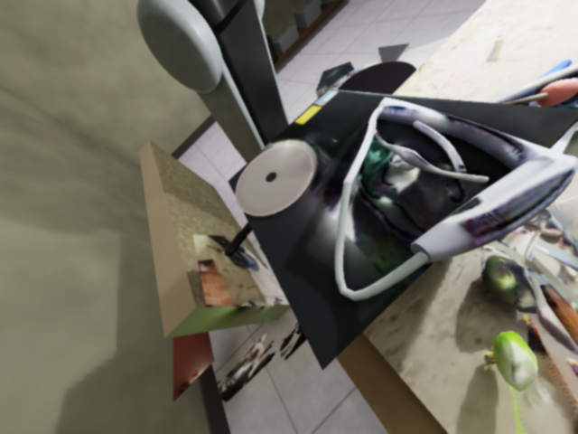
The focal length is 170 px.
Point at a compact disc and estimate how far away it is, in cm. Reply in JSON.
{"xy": [253, 193], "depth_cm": 20.0}
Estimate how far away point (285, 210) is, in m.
0.171
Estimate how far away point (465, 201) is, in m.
0.113
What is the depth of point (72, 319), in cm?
64.5
